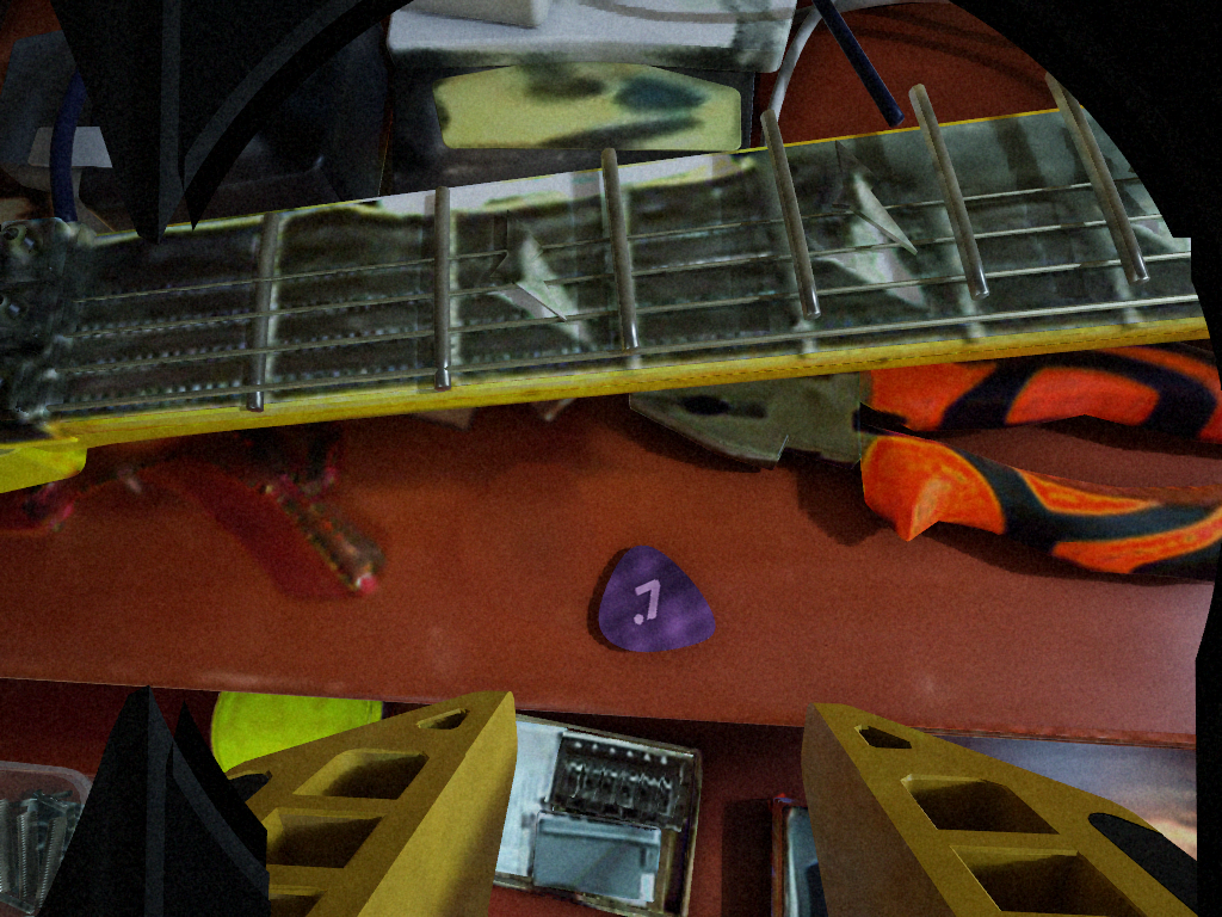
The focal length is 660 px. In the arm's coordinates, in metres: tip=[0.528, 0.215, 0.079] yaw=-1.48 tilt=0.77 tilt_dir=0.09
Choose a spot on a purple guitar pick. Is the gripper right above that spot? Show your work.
Purple guitar pick: pixel (649, 601)
Going straight down, the gripper lands at: (652, 715)
Error right in the image ≈ -0.001 m
Error up in the image ≈ 0.025 m
Image right, in the arm's axes = (cos(yaw), sin(yaw)) = (cos(-1.48), sin(-1.48)) = (0.091, -0.996)
Image up, in the arm's axes = (-sin(yaw), cos(yaw)) = (0.996, 0.091)
Move = error right × image right + error up × image up = -0.001 × (0.091, -0.996) + 0.025 × (0.996, 0.091) = (0.025, 0.003) m
New position = tip + move = (0.528, 0.215) + (0.025, 0.003) = (0.553, 0.218) m
Distance to move = √(0.025² + 0.003²) = 0.025 m
Lined up (within 0.02 m)? 0.025 ≥ 0.02, so no
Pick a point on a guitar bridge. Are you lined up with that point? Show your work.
Guitar bridge: pixel (636, 785)
Going straight down, the gripper lands at: (652, 715)
Error right in the image ≈ -0.008 m
Error up in the image ≈ -0.041 m
Image right, in the arm's axes = (cos(yaw), sin(yaw)) = (cos(-1.48), sin(-1.48)) = (0.091, -0.996)
Image up, in the arm's axes = (-sin(yaw), cos(yaw)) = (0.996, 0.091)
Move = error right × image right + error up × image up = -0.008 × (0.091, -0.996) + (-0.041) × (0.996, 0.091) = (-0.042, 0.004) m
New position = tip + move = (0.528, 0.215) + (-0.042, 0.004) = (0.486, 0.219) m
Distance to move = √((-0.042)² + 0.004²) = 0.042 m
Lined up (within 0.02 m)? 0.042 ≥ 0.02, so no
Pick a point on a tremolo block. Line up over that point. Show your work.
Tremolo block: pixel (584, 842)
Going straight down, the gripper lands at: (652, 715)
Error right in the image ≈ -0.036 m
Error up in the image ≈ -0.071 m
Image right, in the arm's axes = (cos(yaw), sin(yaw)) = (cos(-1.48), sin(-1.48)) = (0.091, -0.996)
Image up, in the arm's axes = (-sin(yaw), cos(yaw)) = (0.996, 0.091)
Move = error right × image right + error up × image up = -0.036 × (0.091, -0.996) + (-0.071) × (0.996, 0.091) = (-0.074, 0.029) m
New position = tip + move = (0.528, 0.215) + (-0.074, 0.029) = (0.454, 0.244) m
Distance to move = √((-0.074)² + 0.029²) = 0.079 m
Lined up before the move (within 0.02 m)? 0.079 ≥ 0.02, so no
